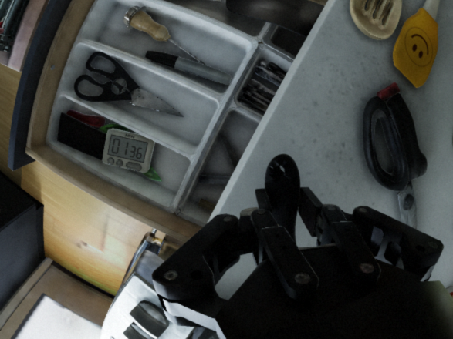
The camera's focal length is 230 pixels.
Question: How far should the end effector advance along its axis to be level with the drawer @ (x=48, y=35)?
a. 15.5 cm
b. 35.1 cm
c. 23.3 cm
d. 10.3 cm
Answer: d.

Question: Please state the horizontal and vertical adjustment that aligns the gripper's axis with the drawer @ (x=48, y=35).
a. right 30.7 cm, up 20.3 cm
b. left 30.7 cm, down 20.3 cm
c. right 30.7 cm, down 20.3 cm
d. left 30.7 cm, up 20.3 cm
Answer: d.

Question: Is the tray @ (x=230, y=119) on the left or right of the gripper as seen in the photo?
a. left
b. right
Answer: a.

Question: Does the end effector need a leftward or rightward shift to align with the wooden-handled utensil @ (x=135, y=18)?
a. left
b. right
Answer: a.

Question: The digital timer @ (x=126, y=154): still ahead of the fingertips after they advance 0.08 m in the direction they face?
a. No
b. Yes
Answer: b.

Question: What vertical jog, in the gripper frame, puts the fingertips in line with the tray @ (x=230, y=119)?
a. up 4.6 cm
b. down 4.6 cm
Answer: a.

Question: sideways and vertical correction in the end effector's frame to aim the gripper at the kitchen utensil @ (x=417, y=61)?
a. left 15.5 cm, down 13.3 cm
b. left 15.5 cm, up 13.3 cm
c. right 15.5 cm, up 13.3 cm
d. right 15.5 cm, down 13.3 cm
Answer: c.

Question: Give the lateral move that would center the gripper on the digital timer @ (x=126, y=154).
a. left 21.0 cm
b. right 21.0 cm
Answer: a.

